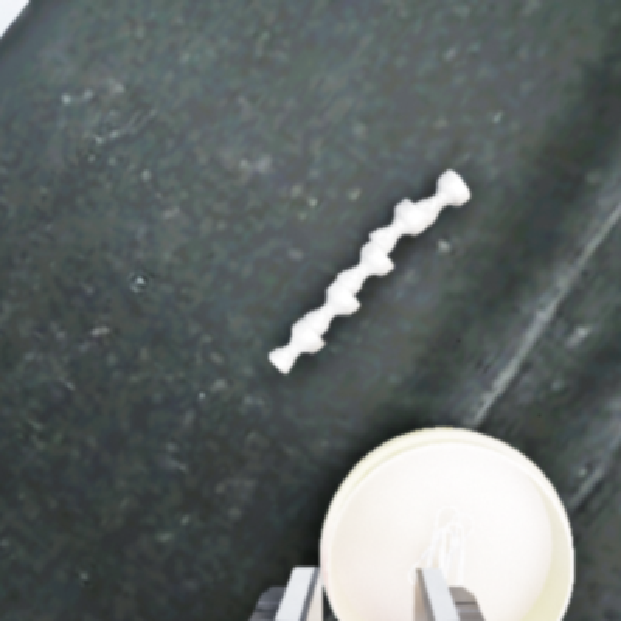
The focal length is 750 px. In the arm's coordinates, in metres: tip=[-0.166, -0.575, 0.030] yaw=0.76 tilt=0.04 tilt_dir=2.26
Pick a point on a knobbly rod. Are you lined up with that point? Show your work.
Knobbly rod: pixel (451, 183)
Where the gripper would land: (368, 555)
Offset right in the picture ≈ 0.025 m
Offset up in the picture ≈ 0.115 m
Picture right, in the arm's axes = (cos(yaw), sin(yaw)) = (cos(0.76), sin(0.76)) = (0.725, 0.689)
Picture up, in the arm's axes = (-sin(yaw), cos(yaw)) = (-0.689, 0.725)
Move = offset right * picture right + offset up * picture up = 0.025 * (0.725, 0.689) + 0.115 * (-0.689, 0.725) = (-0.061, 0.101) m
New position = tip + move = (-0.166, -0.575) + (-0.061, 0.101) = (-0.227, -0.474) m
Length of the move = sqrt((-0.061)^2 + 0.101^2) = 0.118 m
Lined up (within 0.02 m)? 0.118 >= 0.02, so no
